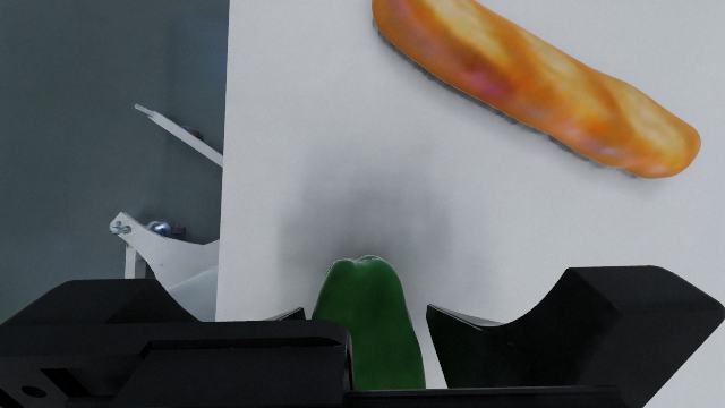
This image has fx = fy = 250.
(1) Distance from camera to the spot at (340,88): does it exceed 10 centimetres? Return a boolean.
Solution: true
(2) Estimate depth: the orange brown baguette at (471,43). (Unit: cm)
Solution: The distance between the lens and the orange brown baguette at (471,43) is 16.9 centimetres.
(3) From this vantage point, how far off is the spot at (225,189) in cm?
Solution: The range from the camera to the spot at (225,189) is 18.6 centimetres.
(4) what is distance of the spot at (535,187) to the camera
(Unit: cm)
Solution: The distance between the lens and the spot at (535,187) is 20.9 centimetres.
(5) Range to the spot at (536,294) in cm?
Solution: Seen from the camera, the spot at (536,294) lies at a depth of 20.5 centimetres.
